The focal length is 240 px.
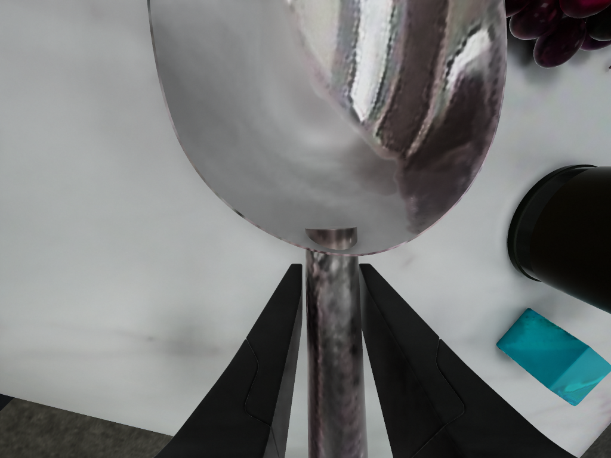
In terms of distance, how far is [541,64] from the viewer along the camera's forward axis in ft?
0.421

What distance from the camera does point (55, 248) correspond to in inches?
4.72

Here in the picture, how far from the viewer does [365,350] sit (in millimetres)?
172

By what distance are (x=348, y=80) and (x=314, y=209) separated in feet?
0.211

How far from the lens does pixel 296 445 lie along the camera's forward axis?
0.192 meters

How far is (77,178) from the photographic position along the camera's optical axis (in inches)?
4.47

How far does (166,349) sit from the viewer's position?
0.476 ft

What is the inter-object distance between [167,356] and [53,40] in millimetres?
162

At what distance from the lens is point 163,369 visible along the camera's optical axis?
5.84 inches

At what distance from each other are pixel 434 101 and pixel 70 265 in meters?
0.186

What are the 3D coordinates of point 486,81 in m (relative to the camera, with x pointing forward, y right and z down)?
(0.080, 0.060, -0.048)

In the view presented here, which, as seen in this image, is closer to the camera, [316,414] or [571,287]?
[316,414]

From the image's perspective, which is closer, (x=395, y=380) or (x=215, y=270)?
(x=395, y=380)

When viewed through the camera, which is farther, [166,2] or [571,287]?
[571,287]

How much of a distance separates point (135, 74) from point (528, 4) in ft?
0.605

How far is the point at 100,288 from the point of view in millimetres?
129

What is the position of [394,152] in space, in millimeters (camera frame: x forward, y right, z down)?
(108, 40, -34)
